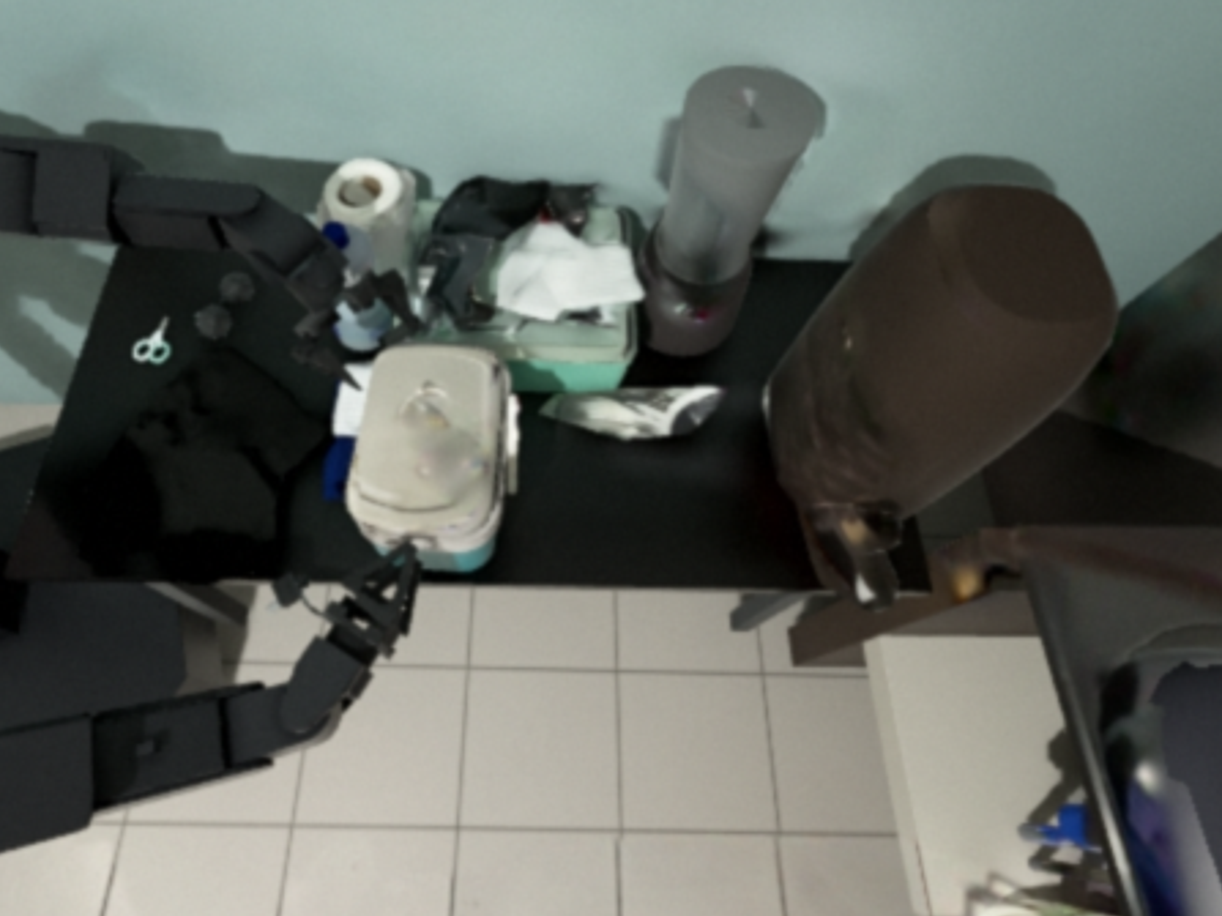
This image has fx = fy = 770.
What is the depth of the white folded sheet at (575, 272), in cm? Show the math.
Actual size ≈ 18.9 cm
Endpoints: (497, 272), (633, 272)
Size in pixels = 633 − 497 = 136 px
Depth = focal length × actual size ÷ size in pixels = 770 × 18.9 ÷ 136 = 107.0 cm
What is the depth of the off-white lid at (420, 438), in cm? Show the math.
Actual size ≈ 15.8 cm
Endpoints: (358, 433), (497, 445)
Size in pixels = √((497 − 358)² + (445 − 433)²) = 140 px
Depth = focal length × actual size ÷ size in pixels = 770 × 15.8 ÷ 140 = 86.9 cm
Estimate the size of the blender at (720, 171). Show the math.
Actual size ≈ 27.8 cm
Endpoints: (672, 270), (771, 71)
Size in pixels = √((771 − 672)² + (270 − 71)²) = 222 px
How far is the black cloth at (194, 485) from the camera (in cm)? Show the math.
Actual size ≈ 30.1 cm
Endpoints: (158, 564), (253, 361)
Size in pixels = √((253 − 158)² + (564 − 361)²) = 224 px
Depth = focal length × actual size ÷ size in pixels = 770 × 30.1 ÷ 224 = 103.5 cm
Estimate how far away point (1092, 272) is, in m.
0.720
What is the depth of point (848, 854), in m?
1.471
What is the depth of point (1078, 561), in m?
0.939
